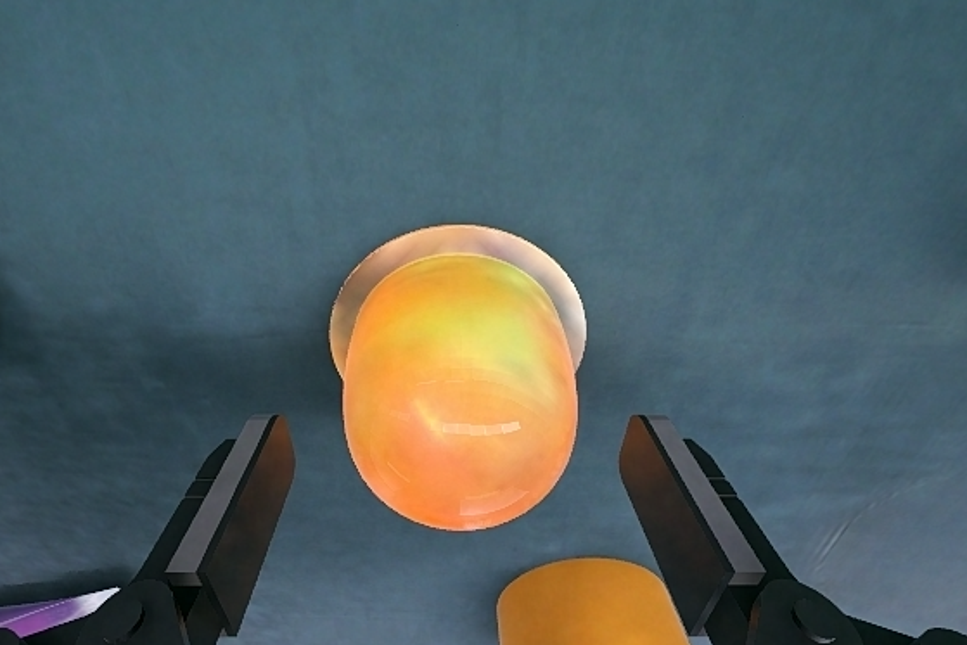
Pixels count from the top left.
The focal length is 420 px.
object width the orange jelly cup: 58 mm
